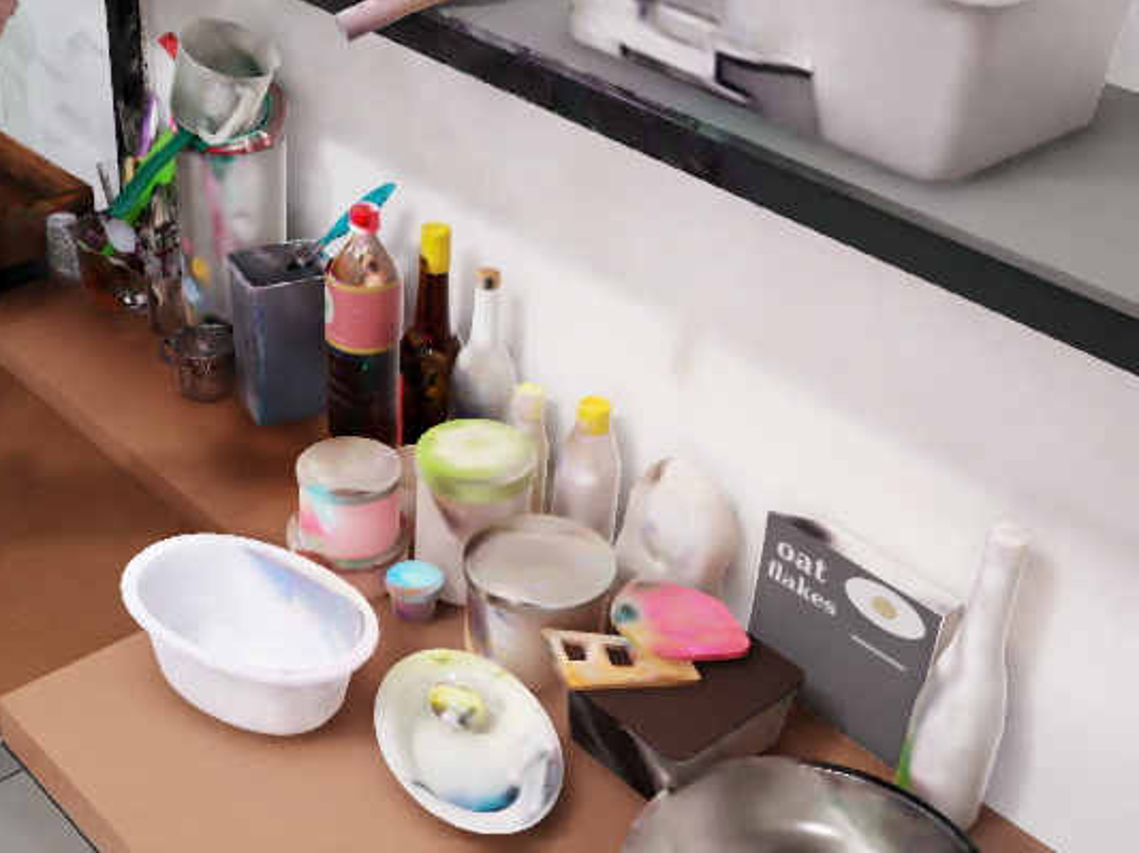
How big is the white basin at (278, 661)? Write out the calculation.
Real span ≈ 22.2 cm
Opposite edges: (126, 570), (348, 681)
Apparent span = sqrt((348 - 126)^2 + (681 - 570)^2) = 248 px
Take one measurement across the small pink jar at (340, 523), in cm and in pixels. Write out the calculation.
Real span ≈ 9.4 cm
Opposite edges: (299, 523), (399, 523)
Apparent span = 399 - 299 = 100 px
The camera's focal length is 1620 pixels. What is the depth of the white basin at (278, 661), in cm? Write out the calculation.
Distance = focal length * real span / apparent span = 1620 * 22.2 / 248 = 145.0 cm
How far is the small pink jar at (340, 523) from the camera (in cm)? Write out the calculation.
Distance = focal length * real span / apparent span = 1620 * 9.4 / 100 = 152.3 cm
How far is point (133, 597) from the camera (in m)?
1.385
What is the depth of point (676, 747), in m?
1.286
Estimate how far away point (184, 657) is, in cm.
136.1
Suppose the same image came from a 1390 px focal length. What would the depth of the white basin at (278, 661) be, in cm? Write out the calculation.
Distance = focal length * real span / apparent span = 1390 * 22.2 / 248 = 124.4 cm
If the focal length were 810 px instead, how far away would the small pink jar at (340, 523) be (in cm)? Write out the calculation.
Distance = focal length * real span / apparent span = 810 * 9.4 / 100 = 76.1 cm
